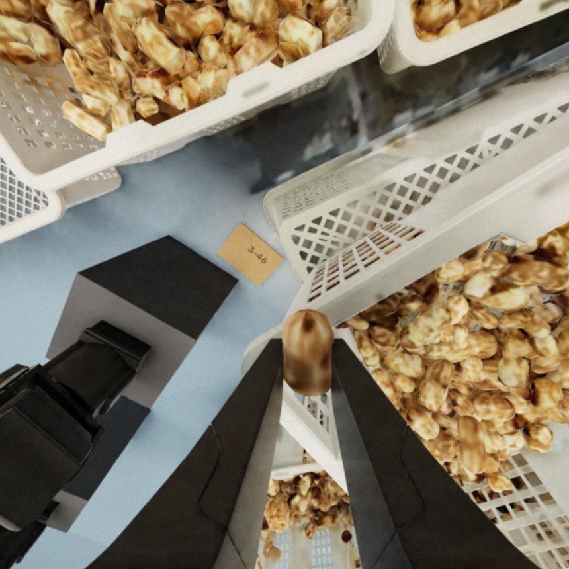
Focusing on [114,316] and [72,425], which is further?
[114,316]

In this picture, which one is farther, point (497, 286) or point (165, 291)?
point (165, 291)

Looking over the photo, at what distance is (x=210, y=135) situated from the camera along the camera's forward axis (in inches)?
15.38

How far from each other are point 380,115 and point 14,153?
411 mm

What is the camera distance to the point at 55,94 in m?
0.31

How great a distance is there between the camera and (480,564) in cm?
3.2

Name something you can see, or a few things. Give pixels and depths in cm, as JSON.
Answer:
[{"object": "short brown rounded cylinder", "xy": [303, 336], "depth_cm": 7.6}, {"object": "white basket", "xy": [530, 94], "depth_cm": 23.7}]

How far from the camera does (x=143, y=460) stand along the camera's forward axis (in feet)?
2.37

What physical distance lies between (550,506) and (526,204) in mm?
658

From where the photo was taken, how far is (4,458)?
0.17 meters

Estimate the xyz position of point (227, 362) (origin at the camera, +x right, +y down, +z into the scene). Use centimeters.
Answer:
(-11.7, 16.7, 55.9)

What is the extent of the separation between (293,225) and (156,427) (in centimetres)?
66.4

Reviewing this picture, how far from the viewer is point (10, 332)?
0.59 metres

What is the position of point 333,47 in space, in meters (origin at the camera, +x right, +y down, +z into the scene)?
(0.039, -0.184, 0.198)

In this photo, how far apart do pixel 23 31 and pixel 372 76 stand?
1.198ft

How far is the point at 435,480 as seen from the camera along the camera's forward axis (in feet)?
0.14

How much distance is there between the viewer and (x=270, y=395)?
0.06 metres

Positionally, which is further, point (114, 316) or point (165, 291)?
point (165, 291)
